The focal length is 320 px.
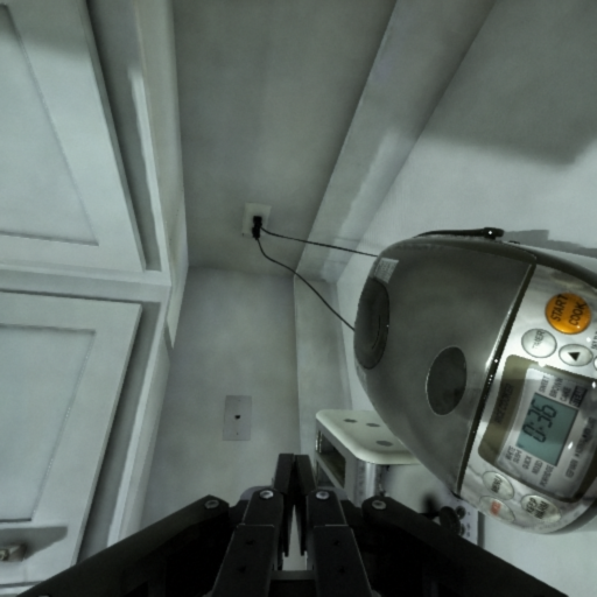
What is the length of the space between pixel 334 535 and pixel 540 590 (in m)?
0.049

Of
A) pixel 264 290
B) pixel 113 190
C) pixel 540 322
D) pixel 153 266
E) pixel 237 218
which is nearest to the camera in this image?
pixel 540 322

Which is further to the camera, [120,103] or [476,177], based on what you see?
[476,177]

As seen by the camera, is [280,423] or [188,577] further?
[280,423]

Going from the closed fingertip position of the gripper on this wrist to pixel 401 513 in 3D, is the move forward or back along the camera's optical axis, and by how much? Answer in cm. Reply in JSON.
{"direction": "back", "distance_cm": 5.3}

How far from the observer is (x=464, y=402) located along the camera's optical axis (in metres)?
0.249

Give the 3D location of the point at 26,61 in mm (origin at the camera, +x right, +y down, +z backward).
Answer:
(-268, -234, -318)

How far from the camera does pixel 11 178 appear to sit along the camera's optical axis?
42.5 cm

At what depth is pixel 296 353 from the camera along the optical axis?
99.2 centimetres

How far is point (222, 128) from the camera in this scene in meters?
0.701

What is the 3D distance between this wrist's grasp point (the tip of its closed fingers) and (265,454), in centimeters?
73.2

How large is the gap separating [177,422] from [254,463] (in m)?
0.217

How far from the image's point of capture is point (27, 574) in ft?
1.239

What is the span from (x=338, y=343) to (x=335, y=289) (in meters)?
0.209

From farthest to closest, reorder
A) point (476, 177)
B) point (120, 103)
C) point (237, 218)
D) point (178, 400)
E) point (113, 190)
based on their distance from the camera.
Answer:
1. point (237, 218)
2. point (178, 400)
3. point (476, 177)
4. point (113, 190)
5. point (120, 103)

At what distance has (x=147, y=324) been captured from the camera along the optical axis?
59.9cm

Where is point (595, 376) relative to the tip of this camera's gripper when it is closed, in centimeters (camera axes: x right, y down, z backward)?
(18.0, -4.0, -3.6)

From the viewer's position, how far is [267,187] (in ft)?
2.725

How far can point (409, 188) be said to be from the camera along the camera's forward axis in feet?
2.399

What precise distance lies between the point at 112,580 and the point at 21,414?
1.759 ft

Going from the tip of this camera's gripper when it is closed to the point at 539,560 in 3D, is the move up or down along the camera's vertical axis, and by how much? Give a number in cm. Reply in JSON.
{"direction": "down", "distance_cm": 21.6}

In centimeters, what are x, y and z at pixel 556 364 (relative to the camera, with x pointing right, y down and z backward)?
(16.4, 4.2, -20.5)

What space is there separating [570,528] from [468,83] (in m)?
0.654

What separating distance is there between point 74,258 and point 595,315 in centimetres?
66.4

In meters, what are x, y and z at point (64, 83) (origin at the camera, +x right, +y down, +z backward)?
(-0.238, -0.219, -0.329)

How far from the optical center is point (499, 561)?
0.085 meters

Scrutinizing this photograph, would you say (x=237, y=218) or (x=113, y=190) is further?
(x=237, y=218)
